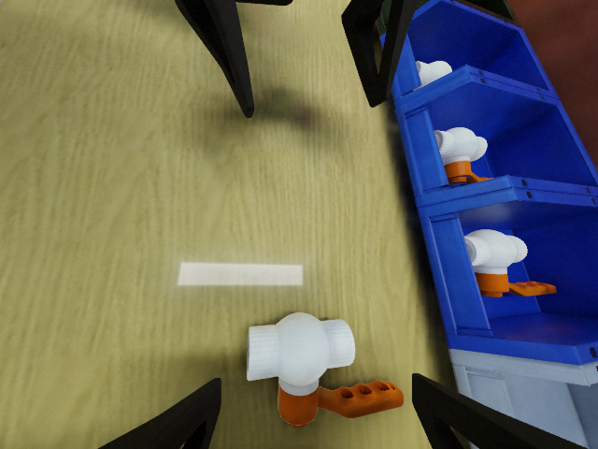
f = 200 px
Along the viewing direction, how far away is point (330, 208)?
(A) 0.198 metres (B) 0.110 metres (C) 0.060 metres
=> (A) 0.198 metres
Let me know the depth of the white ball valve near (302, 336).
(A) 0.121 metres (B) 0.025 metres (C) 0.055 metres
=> (A) 0.121 metres
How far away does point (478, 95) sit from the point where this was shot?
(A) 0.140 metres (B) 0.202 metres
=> (B) 0.202 metres
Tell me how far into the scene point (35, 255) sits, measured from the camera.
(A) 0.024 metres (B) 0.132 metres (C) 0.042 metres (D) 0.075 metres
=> (B) 0.132 metres
